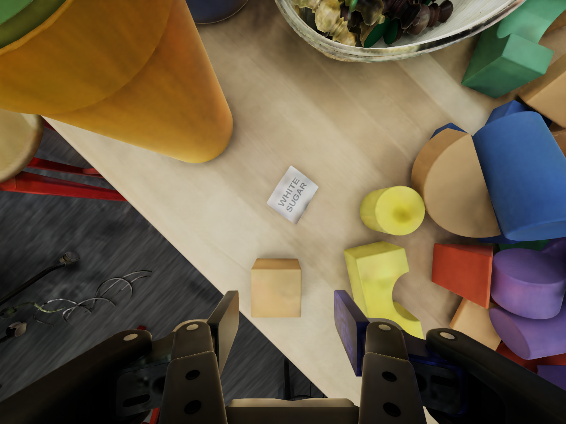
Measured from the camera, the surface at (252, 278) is sixteen centimetres away.
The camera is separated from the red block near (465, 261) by sixteen centimetres.
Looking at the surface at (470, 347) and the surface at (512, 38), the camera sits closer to the surface at (470, 347).
